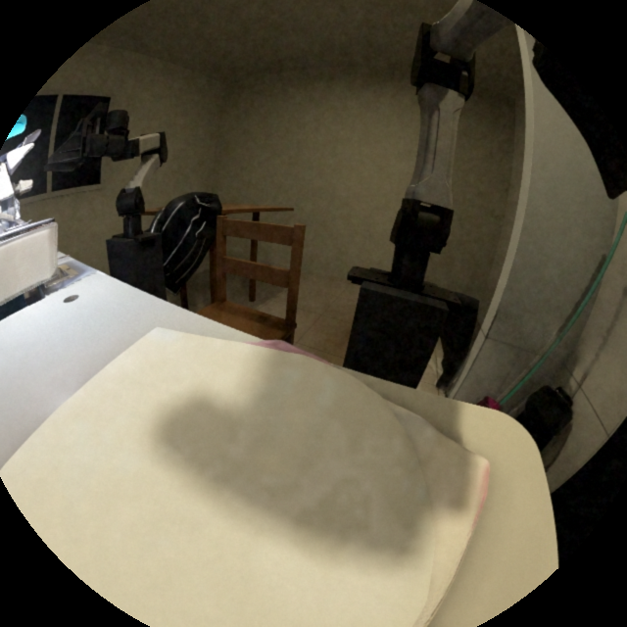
- Between the wooden chair at <229, 313> and the surface at <121, 384>, how far is it?
- 77.4cm
- Between the surface at <337, 487> and the surface at <175, 293>, how far is it?
- 98.3cm
- Between the surface at <207, 220> and the surface at <465, 516>, how far is it?
- 106.0cm
- Between the surface at <199, 337> and the surface at <448, 117>, how far is it?
- 40.8cm
- How far off is the surface at <448, 117> from whoever took this picture?
- 22.8cm
- I'd like to know which is nearer the camera: the surface at <121, 384> or the wooden chair at <229, 313>.
- the surface at <121, 384>
- I need to know: is the surface at <199, 337> over 40cm from the camera? True or false?
- false
